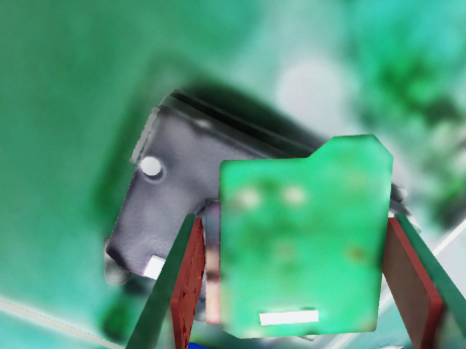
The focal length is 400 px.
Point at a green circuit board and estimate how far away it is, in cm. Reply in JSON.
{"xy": [317, 238], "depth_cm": 14.1}
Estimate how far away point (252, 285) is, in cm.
14.8
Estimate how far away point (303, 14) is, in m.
0.187
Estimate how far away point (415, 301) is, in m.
0.114
